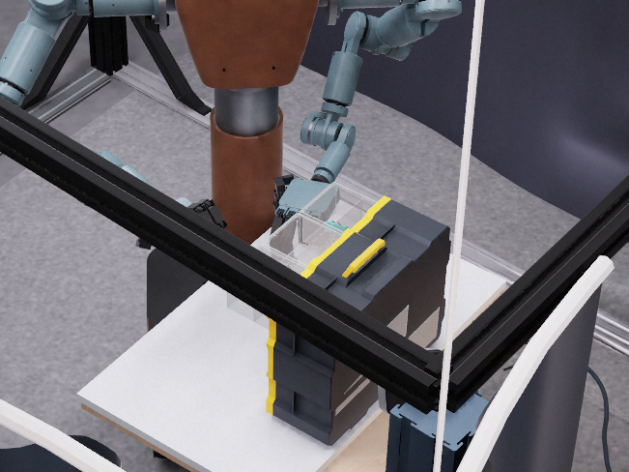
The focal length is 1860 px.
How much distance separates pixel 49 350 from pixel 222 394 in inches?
43.22

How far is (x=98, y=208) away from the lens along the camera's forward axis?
2.04m

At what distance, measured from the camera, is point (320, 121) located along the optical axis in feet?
13.11

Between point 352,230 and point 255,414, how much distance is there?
16.09 inches

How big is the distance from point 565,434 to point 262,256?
36.9 centimetres

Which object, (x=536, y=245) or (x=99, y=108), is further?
(x=99, y=108)

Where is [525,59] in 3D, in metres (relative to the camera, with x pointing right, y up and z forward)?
(0.558, 0.468, 4.926)

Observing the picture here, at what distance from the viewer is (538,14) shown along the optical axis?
15.803 feet

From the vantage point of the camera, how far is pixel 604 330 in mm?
4717

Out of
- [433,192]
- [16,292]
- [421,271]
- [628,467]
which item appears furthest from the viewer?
[433,192]

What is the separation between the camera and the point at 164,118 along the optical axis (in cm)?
537.7

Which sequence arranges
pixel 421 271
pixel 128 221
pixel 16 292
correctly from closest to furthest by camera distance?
pixel 128 221
pixel 421 271
pixel 16 292

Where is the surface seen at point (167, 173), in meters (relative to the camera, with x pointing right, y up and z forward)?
(-0.411, 0.174, 5.186)

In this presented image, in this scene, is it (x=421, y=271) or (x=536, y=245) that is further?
(x=536, y=245)

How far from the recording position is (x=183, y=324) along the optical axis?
381.0 centimetres

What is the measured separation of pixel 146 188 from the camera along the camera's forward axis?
6.602ft

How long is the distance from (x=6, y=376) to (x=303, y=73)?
1.48m

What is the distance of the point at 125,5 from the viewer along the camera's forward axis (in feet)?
12.13

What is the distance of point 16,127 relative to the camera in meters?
2.09

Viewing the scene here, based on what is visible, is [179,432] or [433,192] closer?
[179,432]

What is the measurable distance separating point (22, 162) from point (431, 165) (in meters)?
3.21

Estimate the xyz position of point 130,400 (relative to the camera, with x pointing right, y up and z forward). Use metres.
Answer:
(-0.361, -0.324, 3.644)

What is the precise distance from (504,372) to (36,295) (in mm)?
1222
